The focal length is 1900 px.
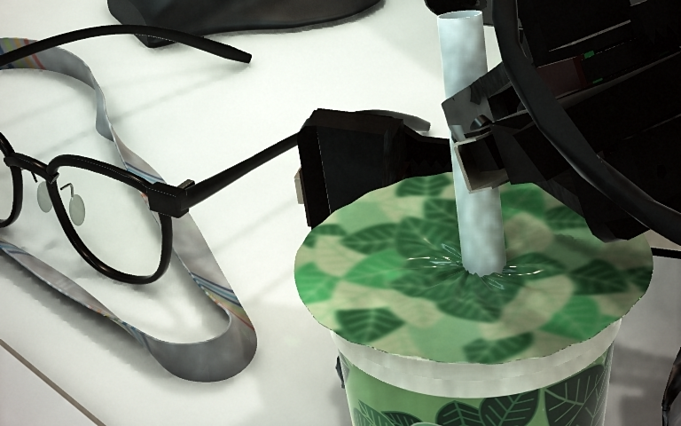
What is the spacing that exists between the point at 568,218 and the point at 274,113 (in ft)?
0.931

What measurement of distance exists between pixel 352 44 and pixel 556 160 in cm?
46.3

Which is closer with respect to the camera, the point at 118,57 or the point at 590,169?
the point at 590,169

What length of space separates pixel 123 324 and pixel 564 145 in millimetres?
319

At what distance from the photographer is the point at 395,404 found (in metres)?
0.477

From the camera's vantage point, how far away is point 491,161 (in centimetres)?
36.9

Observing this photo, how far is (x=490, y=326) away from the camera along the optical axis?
465 mm

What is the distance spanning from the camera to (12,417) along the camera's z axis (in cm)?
58.9

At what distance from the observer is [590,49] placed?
1.287ft

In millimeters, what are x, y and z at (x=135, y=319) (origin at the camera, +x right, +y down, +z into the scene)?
(-70, 36, 649)

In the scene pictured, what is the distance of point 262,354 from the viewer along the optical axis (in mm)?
626

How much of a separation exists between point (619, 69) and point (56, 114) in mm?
426

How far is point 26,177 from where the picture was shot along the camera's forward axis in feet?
2.427

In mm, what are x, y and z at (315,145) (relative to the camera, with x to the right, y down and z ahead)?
(-8, -20, 572)

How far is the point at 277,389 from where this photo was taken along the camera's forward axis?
609 mm

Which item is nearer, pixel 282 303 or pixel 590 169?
pixel 590 169

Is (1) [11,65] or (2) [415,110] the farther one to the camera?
(1) [11,65]

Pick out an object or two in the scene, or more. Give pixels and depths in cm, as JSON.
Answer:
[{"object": "black eyeglasses", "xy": [133, 238], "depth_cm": 65.3}, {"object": "grey lanyard", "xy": [185, 362], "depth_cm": 61.2}]
